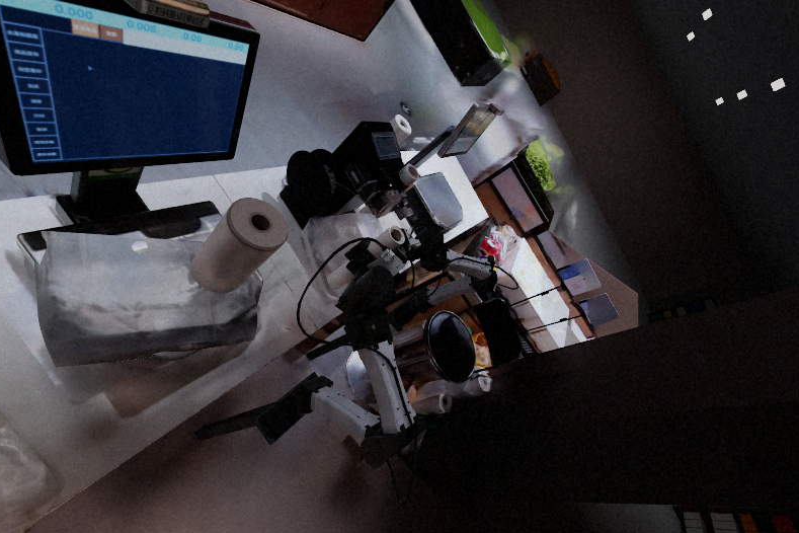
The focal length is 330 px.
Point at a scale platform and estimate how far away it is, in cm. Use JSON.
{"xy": [434, 185], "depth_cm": 179.4}
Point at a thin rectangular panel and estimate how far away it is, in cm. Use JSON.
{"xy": [470, 129], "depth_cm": 152.4}
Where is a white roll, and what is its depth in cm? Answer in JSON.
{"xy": [440, 406], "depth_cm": 194.1}
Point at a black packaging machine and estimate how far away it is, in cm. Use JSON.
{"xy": [372, 151], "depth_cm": 104.6}
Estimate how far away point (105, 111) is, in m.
0.504
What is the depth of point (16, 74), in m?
0.407
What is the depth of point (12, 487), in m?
0.552
